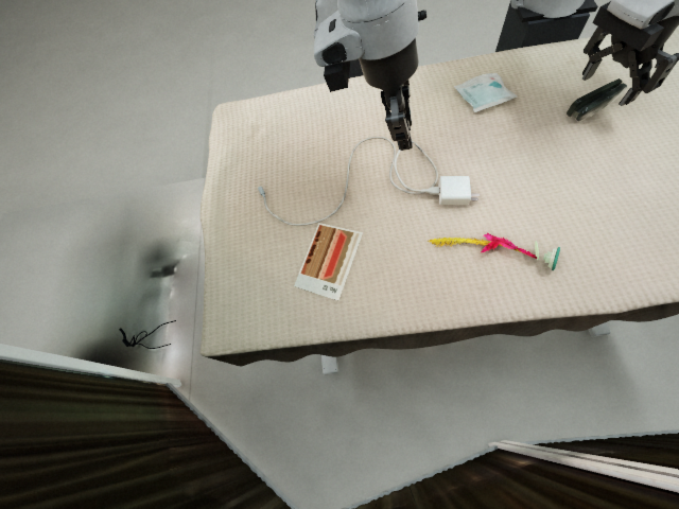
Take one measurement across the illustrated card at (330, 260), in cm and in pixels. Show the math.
Physical size ~ 8.3 cm
Endpoints: (307, 252), (349, 267)
Size in pixels = sqrt((349 - 307)**2 + (267 - 252)**2) = 45 px
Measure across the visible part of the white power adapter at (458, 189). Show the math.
Physical size ~ 5.4 cm
Endpoints: (458, 176), (458, 204)
Size in pixels = 204 - 176 = 28 px
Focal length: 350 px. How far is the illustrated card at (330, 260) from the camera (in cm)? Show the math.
Distance from the camera = focal length * physical size / size in pixels = 350 * 8.3 / 45 = 64.6 cm
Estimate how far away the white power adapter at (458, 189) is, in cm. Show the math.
Distance from the camera = focal length * physical size / size in pixels = 350 * 5.4 / 28 = 67.5 cm
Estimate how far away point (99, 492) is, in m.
0.561
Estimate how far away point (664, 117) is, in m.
0.671
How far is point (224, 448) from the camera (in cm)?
108.2
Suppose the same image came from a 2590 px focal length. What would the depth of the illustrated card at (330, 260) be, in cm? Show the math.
Distance from the camera = focal length * physical size / size in pixels = 2590 * 8.3 / 45 = 477.7 cm
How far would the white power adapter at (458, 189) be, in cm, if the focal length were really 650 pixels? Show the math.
Distance from the camera = focal length * physical size / size in pixels = 650 * 5.4 / 28 = 125.4 cm
